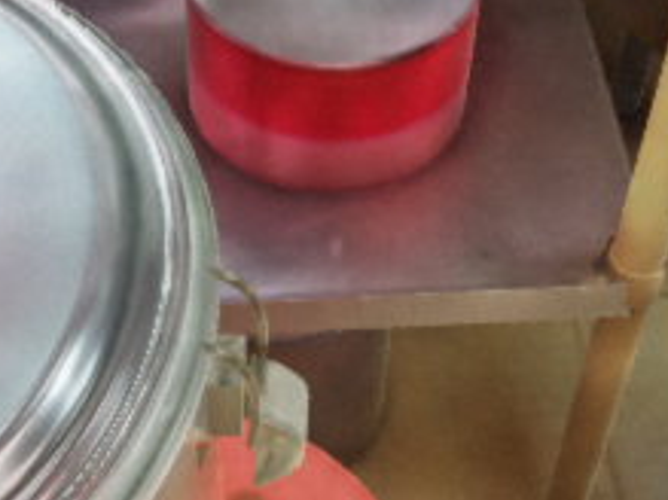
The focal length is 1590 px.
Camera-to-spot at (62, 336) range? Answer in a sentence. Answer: It's about 52.7 cm away.
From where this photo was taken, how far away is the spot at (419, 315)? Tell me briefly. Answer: Roughly 108.1 cm from the viewpoint.
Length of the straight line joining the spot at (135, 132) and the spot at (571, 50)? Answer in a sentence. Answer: My estimate is 66.9 cm.
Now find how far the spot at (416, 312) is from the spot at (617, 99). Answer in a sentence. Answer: I get 77.3 cm.
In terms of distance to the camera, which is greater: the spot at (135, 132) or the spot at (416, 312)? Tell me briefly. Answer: the spot at (416, 312)
